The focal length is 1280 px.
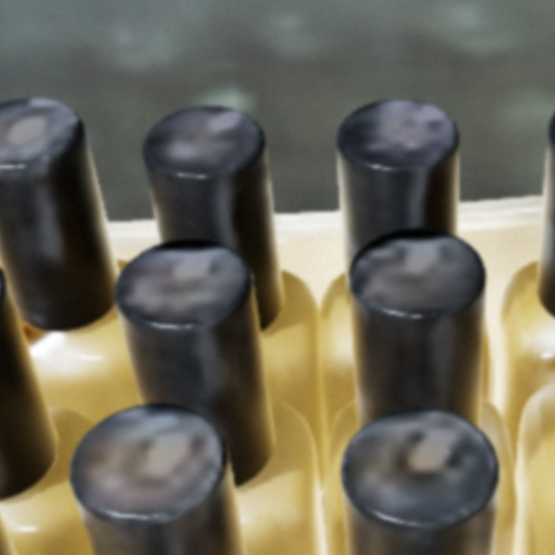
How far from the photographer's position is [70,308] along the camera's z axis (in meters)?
0.181

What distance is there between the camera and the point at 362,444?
12.6 cm

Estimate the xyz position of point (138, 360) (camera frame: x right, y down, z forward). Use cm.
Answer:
(-1.6, 1.0, 14.7)

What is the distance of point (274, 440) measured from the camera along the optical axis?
164mm

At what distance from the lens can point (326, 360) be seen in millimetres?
181

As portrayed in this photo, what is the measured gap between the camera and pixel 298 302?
187 millimetres

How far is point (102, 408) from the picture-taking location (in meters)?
0.188

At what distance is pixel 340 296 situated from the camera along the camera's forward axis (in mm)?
187

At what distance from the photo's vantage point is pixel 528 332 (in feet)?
0.586

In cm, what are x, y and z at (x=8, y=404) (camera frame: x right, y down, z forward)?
(-3.2, 1.5, 15.3)

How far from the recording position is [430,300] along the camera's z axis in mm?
140

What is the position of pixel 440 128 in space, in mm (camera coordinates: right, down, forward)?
(21, -19, 164)

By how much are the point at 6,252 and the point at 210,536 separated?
6.4 centimetres

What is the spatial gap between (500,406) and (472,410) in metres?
0.042
